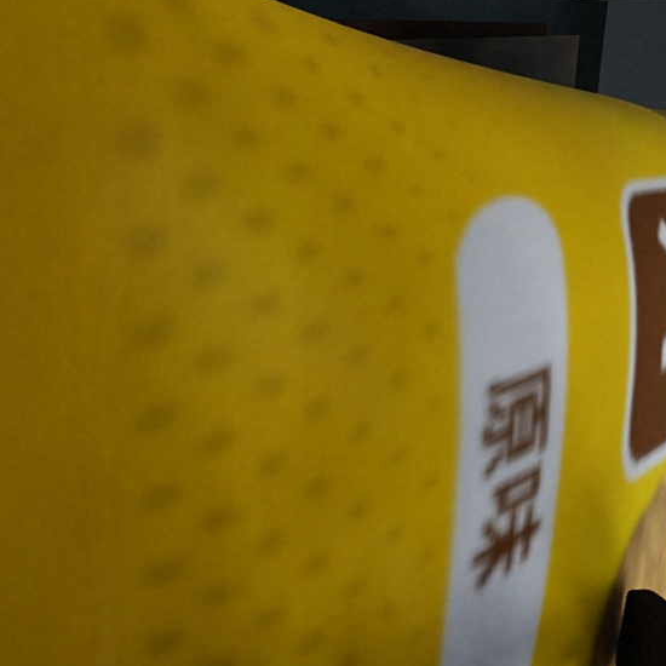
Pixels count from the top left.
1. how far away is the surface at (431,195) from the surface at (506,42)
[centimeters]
It comes to 17.6 cm.
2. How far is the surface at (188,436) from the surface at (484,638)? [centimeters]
roughly 4.3 cm
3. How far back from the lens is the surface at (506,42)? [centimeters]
It's roughly 22.6 cm from the lens.
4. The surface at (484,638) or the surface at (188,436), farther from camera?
The surface at (484,638) is deeper.
